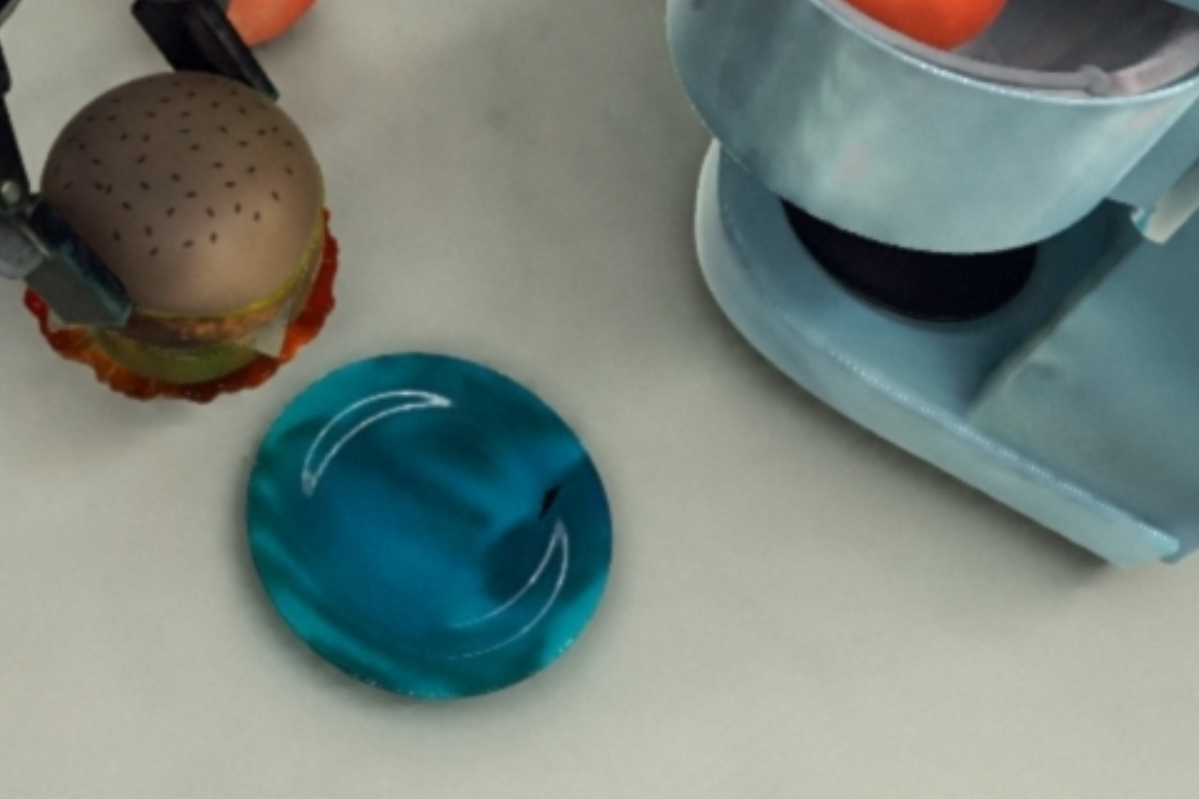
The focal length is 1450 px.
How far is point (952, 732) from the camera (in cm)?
40.9
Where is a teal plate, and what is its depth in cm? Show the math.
Location: (433, 493)
Opposite edges: (297, 394), (559, 656)
Apparent size = sqrt((559 - 297)**2 + (656 - 394)**2) = 371 px
Actual size ~ 10.5 cm
Distance = focal length * actual size / apparent size = 1450 * 10.5 / 371 = 41.0 cm
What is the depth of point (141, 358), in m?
0.350
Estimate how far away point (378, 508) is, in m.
0.412
